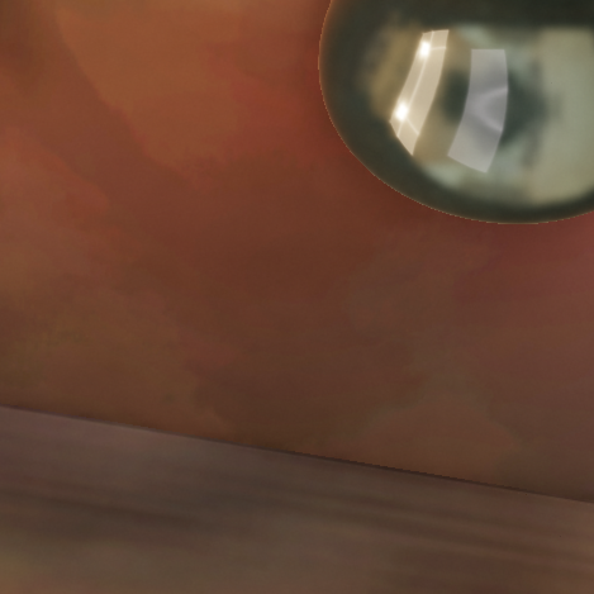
<question>What's the camera's distance to the spot at pixel 20,44, in inches? Digits only.</question>
<answer>6.5</answer>
<question>Estimate the camera's range to the spot at pixel 291,570. (in inches) Digits only.</question>
<answer>8.1</answer>
<question>I'd like to know the distance between the spot at pixel 169,565 and the spot at pixel 499,484. (in inches) Digits only.</question>
<answer>2.1</answer>
<question>Estimate the true distance between the spot at pixel 291,570 and the spot at pixel 15,39. (in inches) Digits only.</question>
<answer>3.3</answer>
<question>camera to the spot at pixel 169,565 distance pls
(in inches) Digits only.</question>
<answer>8.0</answer>
<question>The spot at pixel 188,269: less than 20 inches from camera? (yes/no)</question>
<answer>yes</answer>
<question>Looking at this photo, what's the depth of the spot at pixel 80,89, in inches? Digits only.</question>
<answer>6.7</answer>
